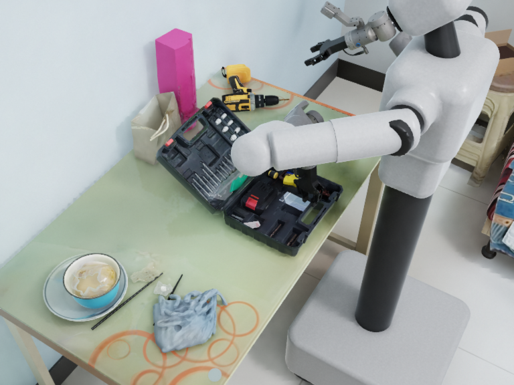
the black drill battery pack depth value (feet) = 5.7
